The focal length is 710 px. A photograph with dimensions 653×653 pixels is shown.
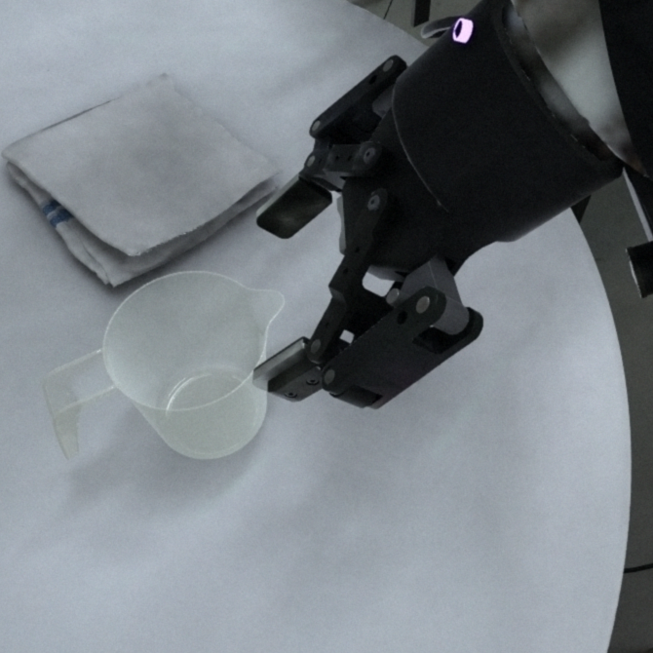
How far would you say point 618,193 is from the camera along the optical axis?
4.945 ft

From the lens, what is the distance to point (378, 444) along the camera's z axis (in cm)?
40.9

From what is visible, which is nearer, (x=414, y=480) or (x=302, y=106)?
(x=414, y=480)

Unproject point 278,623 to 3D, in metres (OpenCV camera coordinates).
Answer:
(-0.024, 0.150, 0.358)

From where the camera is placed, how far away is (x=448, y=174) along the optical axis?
0.744ft

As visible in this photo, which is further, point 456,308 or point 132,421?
point 132,421

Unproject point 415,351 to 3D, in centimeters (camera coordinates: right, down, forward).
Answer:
(3.0, 0.8, 24.0)

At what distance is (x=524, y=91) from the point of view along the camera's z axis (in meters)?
0.206

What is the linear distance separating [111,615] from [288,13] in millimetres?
523

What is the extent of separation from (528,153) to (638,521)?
1072mm

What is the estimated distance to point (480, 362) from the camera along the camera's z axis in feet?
1.435

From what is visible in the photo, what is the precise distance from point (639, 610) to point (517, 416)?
81.6cm

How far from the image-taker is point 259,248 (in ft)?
1.615

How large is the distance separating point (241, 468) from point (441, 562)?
0.121 meters

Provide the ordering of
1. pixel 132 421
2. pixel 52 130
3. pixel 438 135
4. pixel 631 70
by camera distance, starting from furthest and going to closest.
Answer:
pixel 52 130, pixel 132 421, pixel 438 135, pixel 631 70

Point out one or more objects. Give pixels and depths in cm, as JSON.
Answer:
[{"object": "clear jug", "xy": [211, 330], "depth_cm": 41.3}, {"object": "folded towel", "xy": [118, 202], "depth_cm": 48.7}]

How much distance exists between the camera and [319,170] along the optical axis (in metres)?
0.316

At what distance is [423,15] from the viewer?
0.630m
